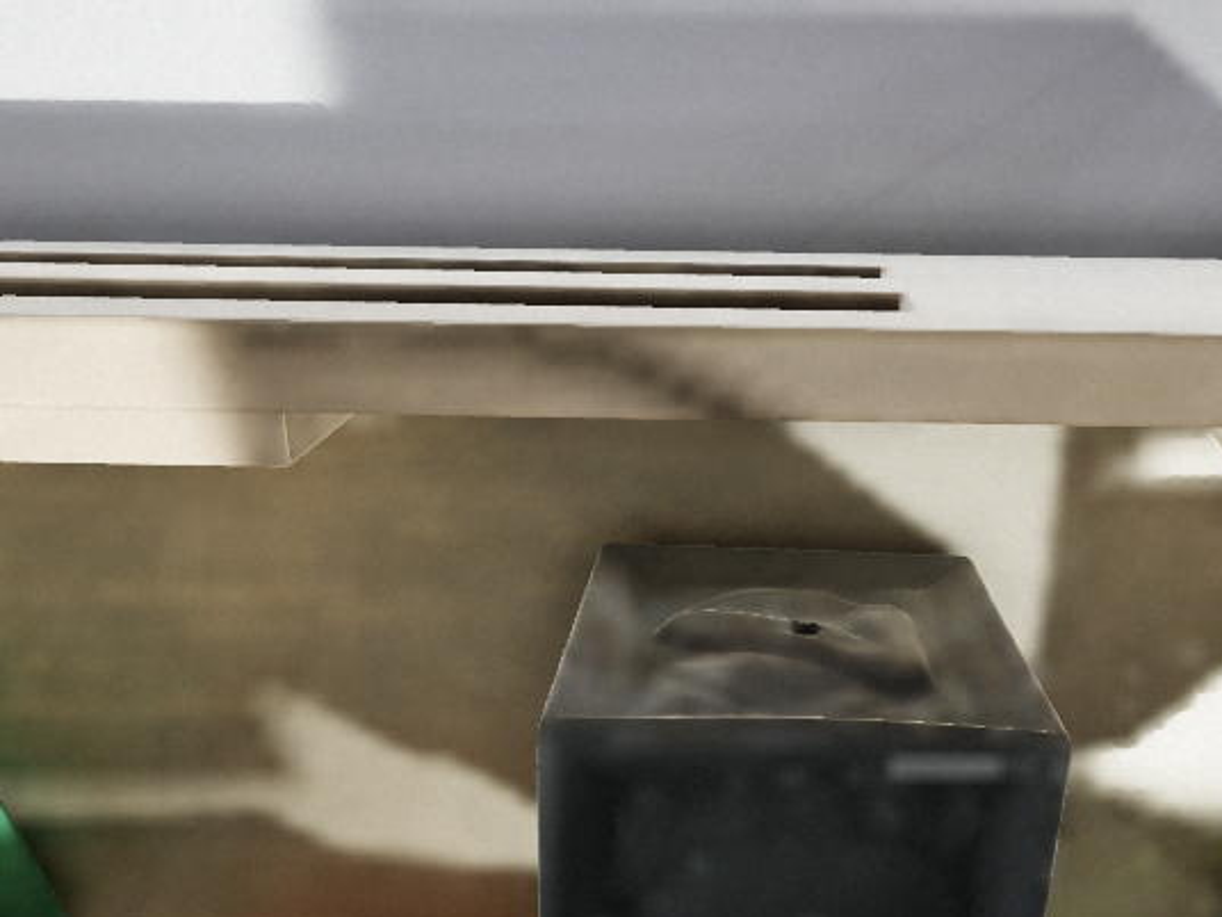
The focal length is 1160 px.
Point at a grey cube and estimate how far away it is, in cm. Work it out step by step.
Position in the image: (769, 733)
Edge pixels: (538, 818), (1061, 818)
Span in the image = 1061 - 538 = 523 px
Real span ≈ 5.3 cm
Distance = focal length · real span / span in the image = 1160 · 5.3 / 523 = 11.8 cm
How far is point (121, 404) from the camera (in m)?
0.108
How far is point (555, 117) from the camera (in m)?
0.151
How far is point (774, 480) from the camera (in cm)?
16.3
